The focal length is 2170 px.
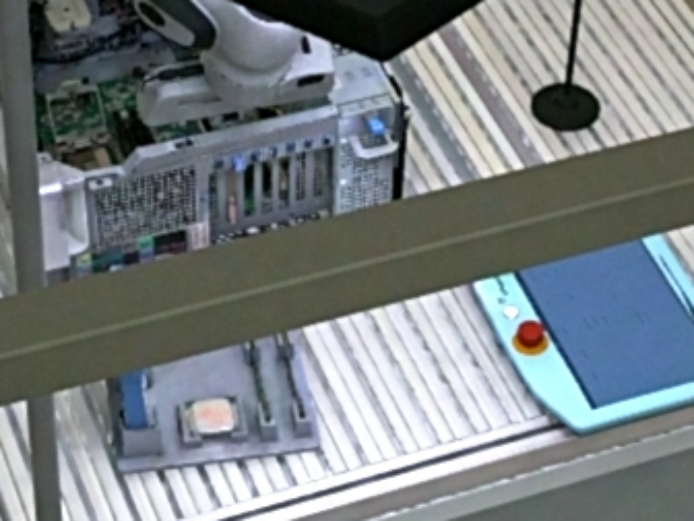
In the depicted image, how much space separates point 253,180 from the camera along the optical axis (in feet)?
8.14

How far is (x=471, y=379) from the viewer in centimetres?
229.8

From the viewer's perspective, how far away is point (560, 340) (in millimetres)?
2292

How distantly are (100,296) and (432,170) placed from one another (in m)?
1.44

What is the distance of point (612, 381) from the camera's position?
2.25 m

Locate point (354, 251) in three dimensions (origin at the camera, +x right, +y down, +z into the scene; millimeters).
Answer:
(4, -5, 1147)

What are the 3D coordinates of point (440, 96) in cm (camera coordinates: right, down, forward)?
(11.4, -19.8, 262.8)

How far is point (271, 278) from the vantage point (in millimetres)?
1131

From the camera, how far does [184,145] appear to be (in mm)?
2294

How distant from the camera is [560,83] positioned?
2.63m

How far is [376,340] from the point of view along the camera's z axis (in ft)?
7.66

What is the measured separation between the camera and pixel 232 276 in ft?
3.71

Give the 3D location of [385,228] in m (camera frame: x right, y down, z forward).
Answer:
(0.020, -0.017, 1.160)
